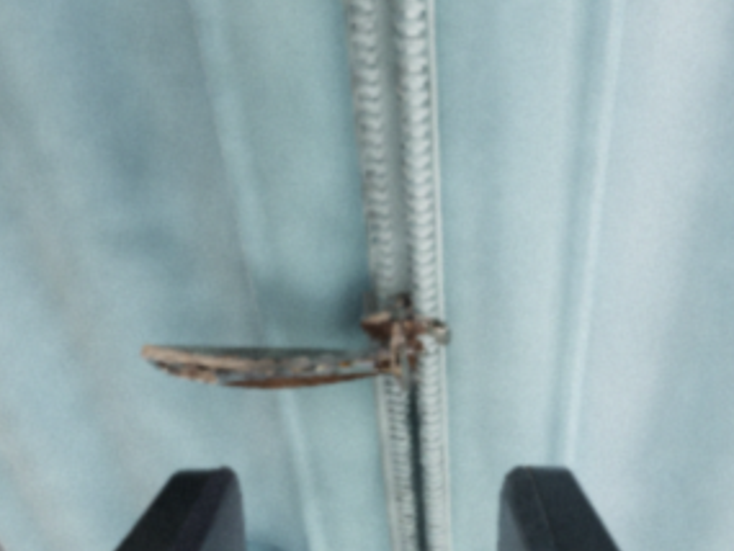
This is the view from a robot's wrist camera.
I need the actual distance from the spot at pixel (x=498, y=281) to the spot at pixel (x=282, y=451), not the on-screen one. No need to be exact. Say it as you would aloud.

Six centimetres

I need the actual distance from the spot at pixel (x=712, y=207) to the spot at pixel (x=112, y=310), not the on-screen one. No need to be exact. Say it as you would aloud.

Nine centimetres

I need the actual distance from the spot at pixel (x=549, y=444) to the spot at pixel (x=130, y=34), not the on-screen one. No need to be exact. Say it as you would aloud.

Eight centimetres

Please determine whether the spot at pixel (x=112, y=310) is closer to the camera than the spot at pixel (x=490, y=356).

No

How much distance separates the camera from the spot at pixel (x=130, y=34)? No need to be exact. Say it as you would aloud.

Nine centimetres

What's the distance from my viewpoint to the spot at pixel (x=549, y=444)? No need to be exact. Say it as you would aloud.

Eleven centimetres

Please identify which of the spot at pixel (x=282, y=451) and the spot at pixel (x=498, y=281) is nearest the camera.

The spot at pixel (x=498, y=281)

